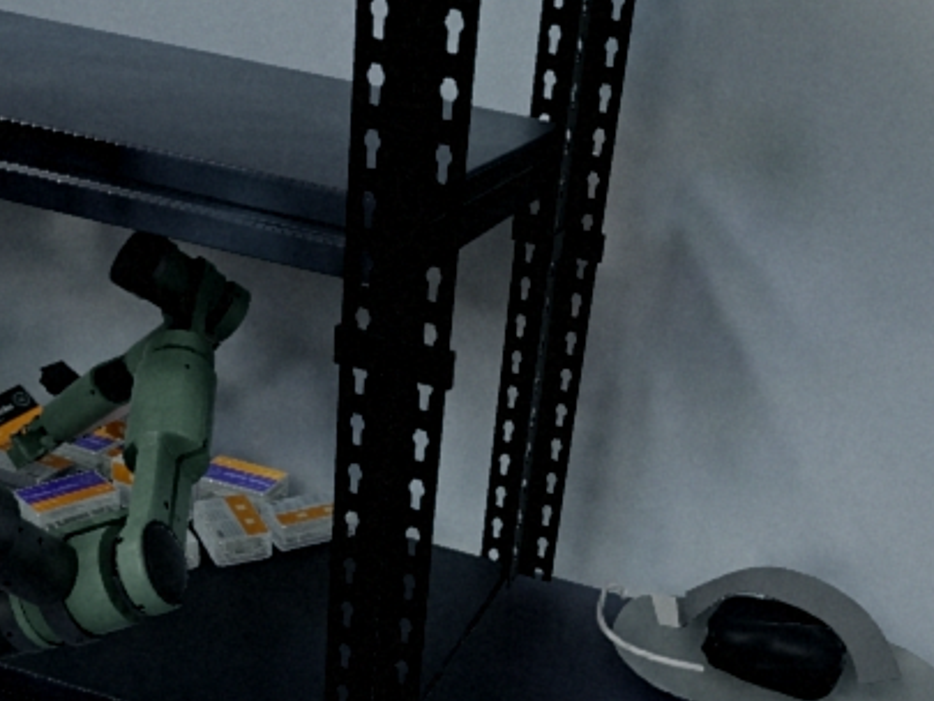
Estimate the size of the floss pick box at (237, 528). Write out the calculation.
Physical size ~ 6.9 cm
Opposite edges: (198, 535), (267, 524)
Size in the image = sqrt((267 - 198)**2 + (535 - 524)**2) = 70 px
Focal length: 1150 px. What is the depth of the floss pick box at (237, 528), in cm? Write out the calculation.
Depth = focal length * physical size / size in the image = 1150 * 6.9 / 70 = 113.4 cm
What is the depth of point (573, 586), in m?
1.20
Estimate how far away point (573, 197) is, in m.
1.03
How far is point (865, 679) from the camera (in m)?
1.06
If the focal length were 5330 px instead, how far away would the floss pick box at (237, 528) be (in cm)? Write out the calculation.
Depth = focal length * physical size / size in the image = 5330 * 6.9 / 70 = 525.4 cm
